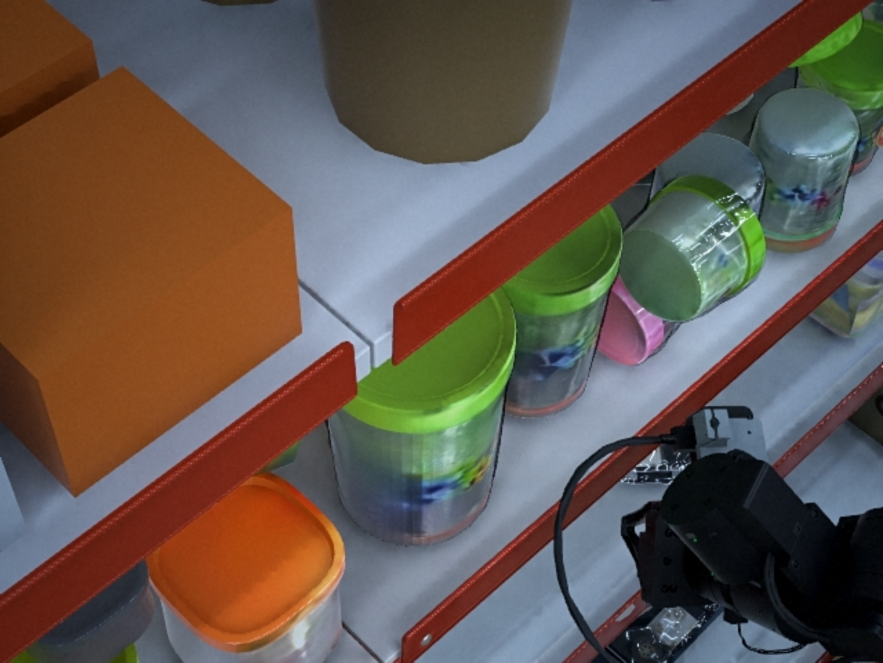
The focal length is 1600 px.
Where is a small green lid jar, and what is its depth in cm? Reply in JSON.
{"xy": [698, 272], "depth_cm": 107.2}
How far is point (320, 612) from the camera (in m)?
0.994
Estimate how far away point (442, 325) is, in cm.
80.7
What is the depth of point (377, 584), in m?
1.086
